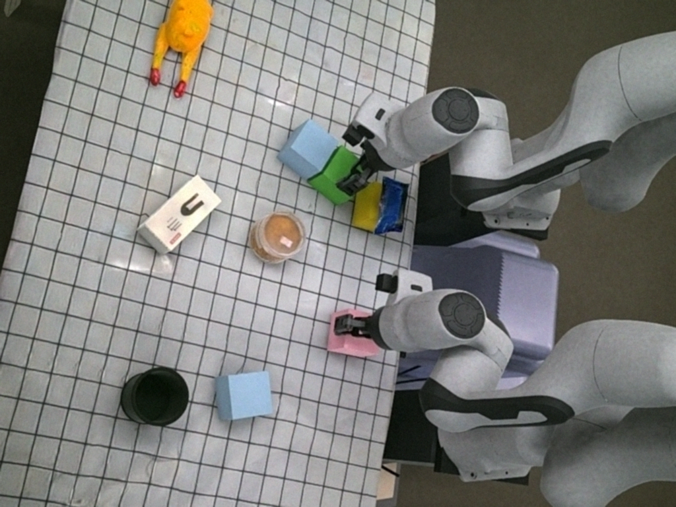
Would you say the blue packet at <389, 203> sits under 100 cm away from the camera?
No
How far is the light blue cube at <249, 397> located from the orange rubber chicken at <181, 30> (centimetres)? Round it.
63 cm
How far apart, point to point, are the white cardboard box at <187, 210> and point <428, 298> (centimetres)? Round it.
43 cm
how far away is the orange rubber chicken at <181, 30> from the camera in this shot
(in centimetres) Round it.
147 cm
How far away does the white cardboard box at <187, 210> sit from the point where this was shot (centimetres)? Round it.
142 cm
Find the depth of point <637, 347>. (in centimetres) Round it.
104 cm
